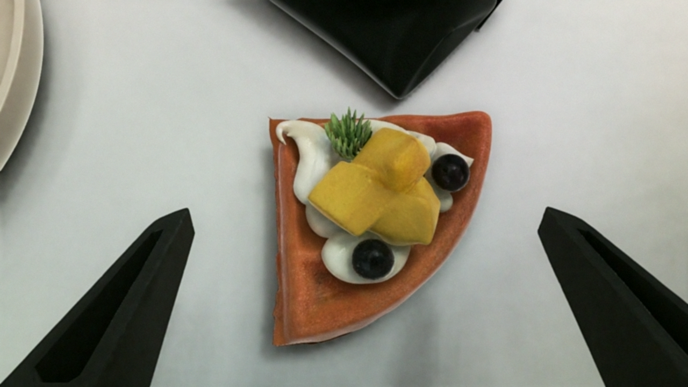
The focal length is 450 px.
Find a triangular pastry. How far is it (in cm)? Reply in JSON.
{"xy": [337, 275], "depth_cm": 14.9}
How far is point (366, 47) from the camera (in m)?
0.18
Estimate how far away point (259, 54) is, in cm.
20.6
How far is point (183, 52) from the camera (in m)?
0.20
